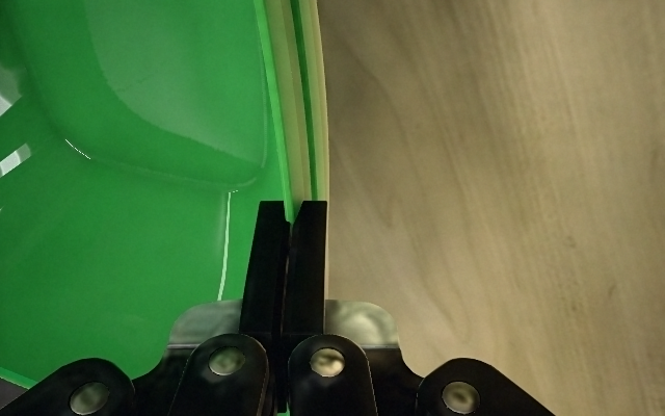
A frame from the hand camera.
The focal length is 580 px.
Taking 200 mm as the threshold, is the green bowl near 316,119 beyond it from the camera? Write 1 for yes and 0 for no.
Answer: 0
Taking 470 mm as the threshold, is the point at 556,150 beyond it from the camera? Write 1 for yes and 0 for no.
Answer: 0
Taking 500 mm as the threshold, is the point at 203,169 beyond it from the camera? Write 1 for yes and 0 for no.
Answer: 0
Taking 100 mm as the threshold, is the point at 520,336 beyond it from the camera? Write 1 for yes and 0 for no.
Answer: 1
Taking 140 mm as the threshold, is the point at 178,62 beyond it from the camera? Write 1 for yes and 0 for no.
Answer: 1
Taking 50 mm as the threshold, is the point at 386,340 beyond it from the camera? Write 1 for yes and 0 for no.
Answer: 1
